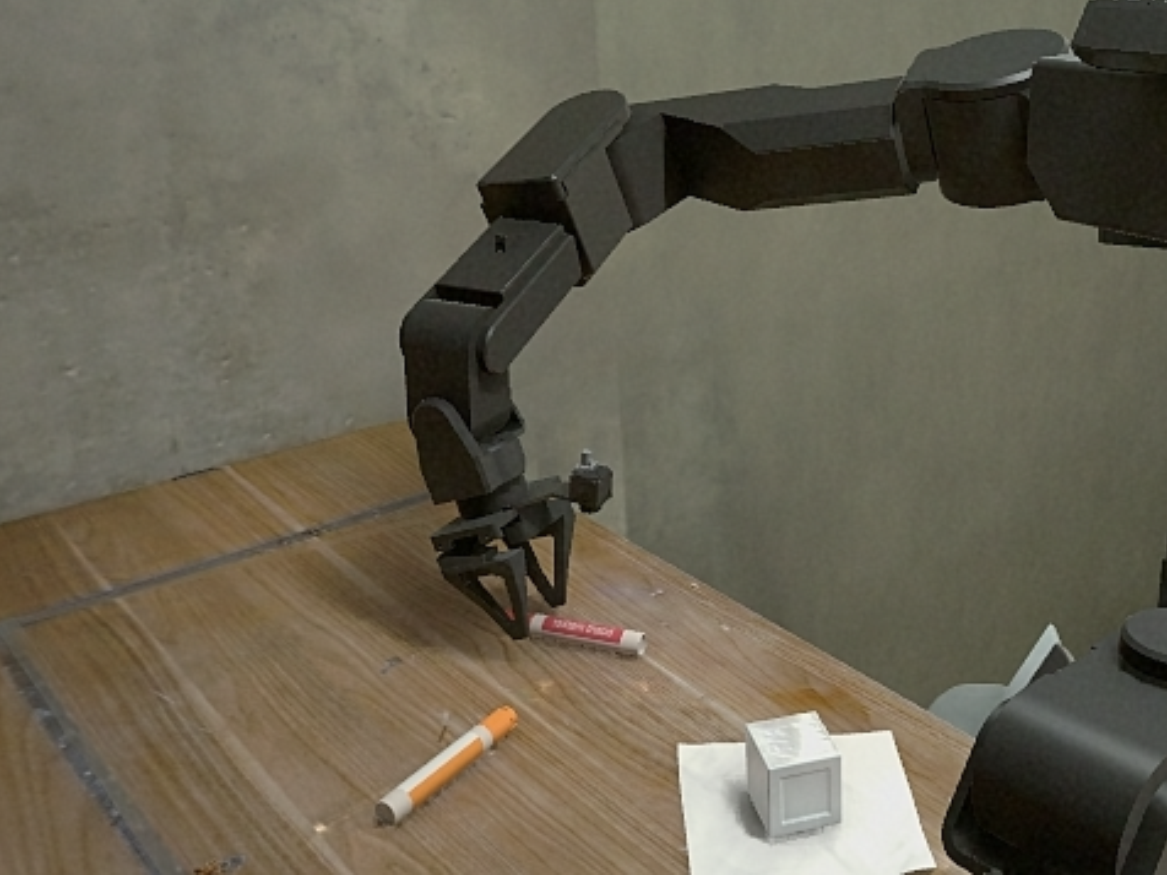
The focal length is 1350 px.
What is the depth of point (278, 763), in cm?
92.8
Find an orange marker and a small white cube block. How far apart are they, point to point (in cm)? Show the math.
Orange marker: at (388, 802), depth ≈ 85.7 cm
Small white cube block: at (800, 770), depth ≈ 83.4 cm
Gap across the image ≈ 26.2 cm
Depth gap = 85.7 − 83.4 = 2.3 cm
Total distance = √(gap across the image² + depth gap²) = √(26.2² + 2.3²) = 26.3 cm
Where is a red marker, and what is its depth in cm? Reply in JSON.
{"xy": [631, 645], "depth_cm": 104.8}
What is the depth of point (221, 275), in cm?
139.3
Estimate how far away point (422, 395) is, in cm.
102.2
